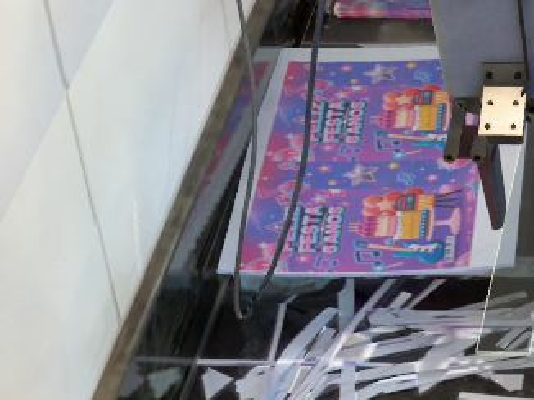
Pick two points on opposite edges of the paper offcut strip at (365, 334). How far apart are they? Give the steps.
Physical size ≈ 3.8 cm
Endpoints: (345, 341), (395, 326)
Apparent size = √((395 - 345)² + (341 - 326)²) = 52 px
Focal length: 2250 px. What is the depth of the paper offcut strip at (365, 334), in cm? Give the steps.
Distance = focal length × physical size / apparent size = 2250 × 3.8 / 52 = 164.4 cm
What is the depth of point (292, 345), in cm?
161.7
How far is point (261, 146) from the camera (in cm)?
174.2
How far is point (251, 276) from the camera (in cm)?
164.9
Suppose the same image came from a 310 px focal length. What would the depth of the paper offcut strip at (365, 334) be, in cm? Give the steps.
Distance = focal length × physical size / apparent size = 310 × 3.8 / 52 = 22.7 cm
